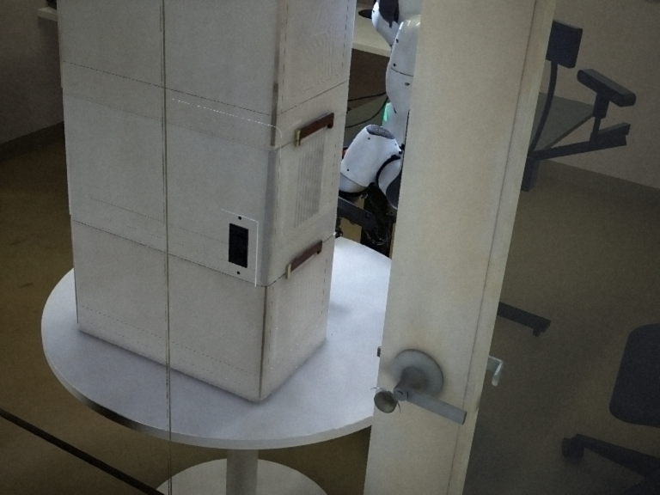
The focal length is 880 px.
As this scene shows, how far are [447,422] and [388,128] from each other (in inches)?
45.32

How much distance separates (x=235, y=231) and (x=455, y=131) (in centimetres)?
37.1

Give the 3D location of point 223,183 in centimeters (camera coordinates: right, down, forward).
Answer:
(-19.1, -11.4, 156.4)

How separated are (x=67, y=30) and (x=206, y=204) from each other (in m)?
0.41

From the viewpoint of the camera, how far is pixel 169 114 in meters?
1.56

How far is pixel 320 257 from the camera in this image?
1790mm

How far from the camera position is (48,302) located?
2.00 metres

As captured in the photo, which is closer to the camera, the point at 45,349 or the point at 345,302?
the point at 45,349

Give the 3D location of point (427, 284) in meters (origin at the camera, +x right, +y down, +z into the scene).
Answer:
(0.149, 0.056, 1.344)

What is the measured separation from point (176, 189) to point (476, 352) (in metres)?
0.64

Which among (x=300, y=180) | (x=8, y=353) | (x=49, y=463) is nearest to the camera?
(x=300, y=180)

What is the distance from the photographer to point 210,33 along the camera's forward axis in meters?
1.46

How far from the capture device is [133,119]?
1.61 metres

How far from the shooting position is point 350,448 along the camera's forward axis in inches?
107.23

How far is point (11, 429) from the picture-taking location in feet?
8.82

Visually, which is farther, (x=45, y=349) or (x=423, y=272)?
(x=45, y=349)

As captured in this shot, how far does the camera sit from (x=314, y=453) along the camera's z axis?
8.829 ft

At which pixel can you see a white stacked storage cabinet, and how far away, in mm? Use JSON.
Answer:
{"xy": [293, 318], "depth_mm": 1758}
